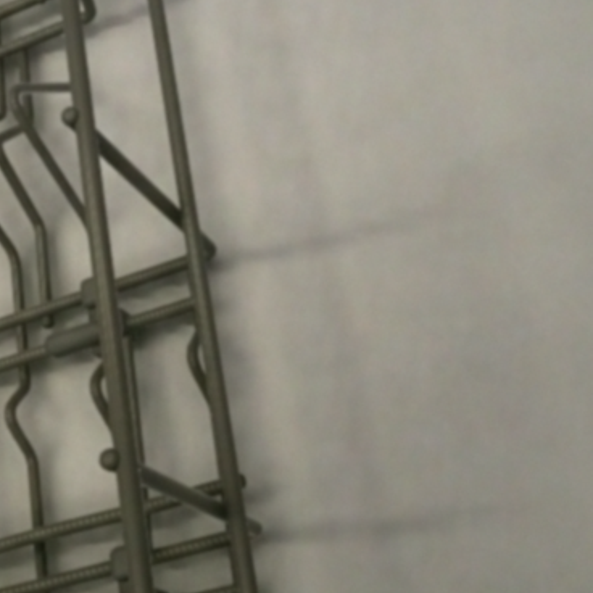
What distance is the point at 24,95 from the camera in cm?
39.2

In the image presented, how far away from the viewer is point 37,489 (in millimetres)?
342

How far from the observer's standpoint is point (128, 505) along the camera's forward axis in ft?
0.749

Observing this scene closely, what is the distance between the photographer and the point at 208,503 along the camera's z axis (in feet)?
0.900

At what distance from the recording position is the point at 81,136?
263mm

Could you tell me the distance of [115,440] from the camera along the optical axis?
234 mm

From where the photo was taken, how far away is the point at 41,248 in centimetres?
37.0

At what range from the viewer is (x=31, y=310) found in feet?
1.179
